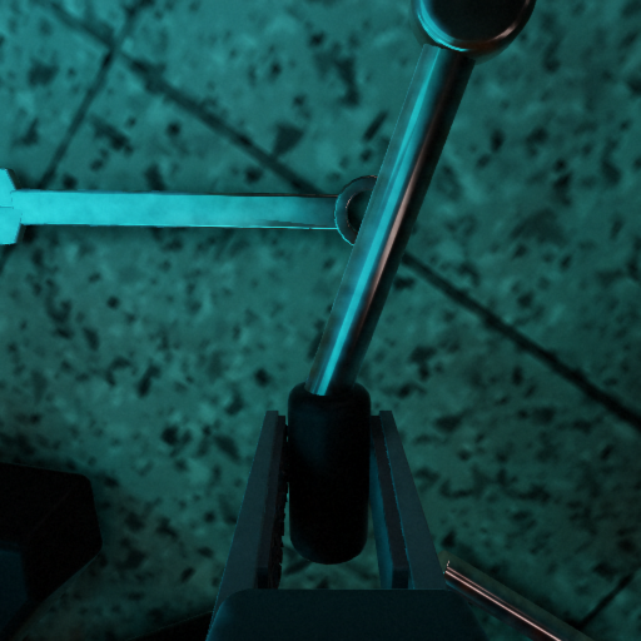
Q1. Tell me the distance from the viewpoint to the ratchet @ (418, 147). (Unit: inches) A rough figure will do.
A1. 5 in.

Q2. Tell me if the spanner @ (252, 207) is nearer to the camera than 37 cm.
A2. Yes.

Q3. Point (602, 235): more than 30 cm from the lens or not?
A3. No.

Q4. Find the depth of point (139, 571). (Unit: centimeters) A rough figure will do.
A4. 26 cm.

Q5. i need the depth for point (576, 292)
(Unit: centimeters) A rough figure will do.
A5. 21 cm.

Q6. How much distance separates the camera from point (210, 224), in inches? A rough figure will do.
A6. 8 in.

